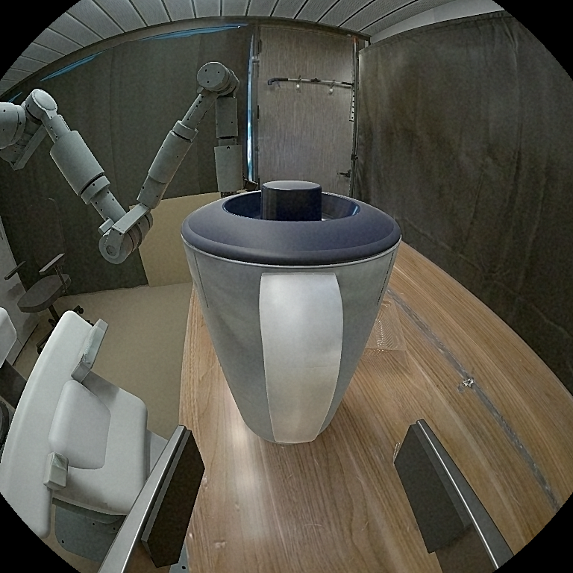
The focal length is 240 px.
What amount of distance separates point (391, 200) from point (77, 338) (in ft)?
3.66

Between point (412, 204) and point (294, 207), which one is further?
point (412, 204)

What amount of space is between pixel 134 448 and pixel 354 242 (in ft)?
1.94

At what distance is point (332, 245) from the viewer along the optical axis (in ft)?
0.38

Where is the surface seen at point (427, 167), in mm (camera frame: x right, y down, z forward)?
(458, -386, 631)

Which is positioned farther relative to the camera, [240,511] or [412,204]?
[412,204]

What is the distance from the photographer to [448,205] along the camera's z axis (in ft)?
1.94

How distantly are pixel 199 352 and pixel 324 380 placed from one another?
0.35 meters

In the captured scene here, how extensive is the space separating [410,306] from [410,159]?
0.55 m

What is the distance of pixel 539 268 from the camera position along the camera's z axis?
337 mm

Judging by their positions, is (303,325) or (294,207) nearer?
(303,325)

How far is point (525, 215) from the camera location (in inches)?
13.86

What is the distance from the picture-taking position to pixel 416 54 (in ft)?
1.49

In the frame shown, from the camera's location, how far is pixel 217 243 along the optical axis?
119mm

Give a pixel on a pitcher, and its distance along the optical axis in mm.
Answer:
(312, 335), 92 mm

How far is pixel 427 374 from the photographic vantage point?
347mm

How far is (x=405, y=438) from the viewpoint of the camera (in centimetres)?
8.1

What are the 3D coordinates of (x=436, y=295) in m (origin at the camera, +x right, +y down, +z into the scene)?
(0.386, 0.024, 0.543)
